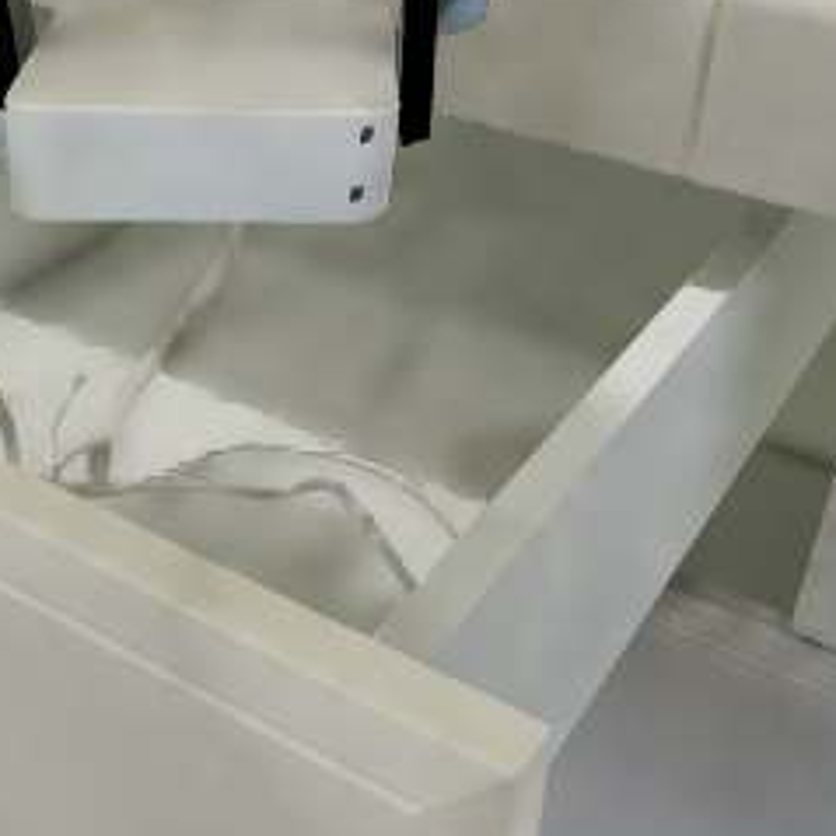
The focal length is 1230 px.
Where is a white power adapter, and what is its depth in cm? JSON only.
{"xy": [309, 78], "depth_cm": 26.2}
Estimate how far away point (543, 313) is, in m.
0.513
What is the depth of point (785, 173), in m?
0.315
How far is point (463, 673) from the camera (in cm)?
24.3
